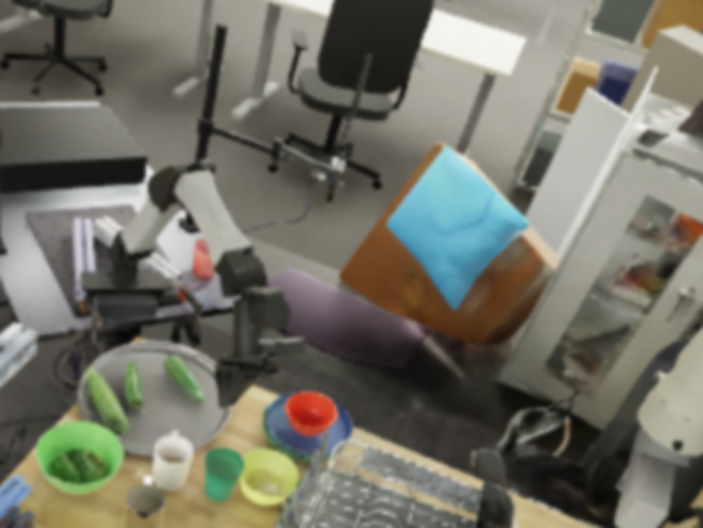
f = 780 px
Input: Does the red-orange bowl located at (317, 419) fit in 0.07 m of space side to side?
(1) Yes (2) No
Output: 2
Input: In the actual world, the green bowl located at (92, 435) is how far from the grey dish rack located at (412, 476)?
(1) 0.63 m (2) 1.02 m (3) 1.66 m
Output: 1
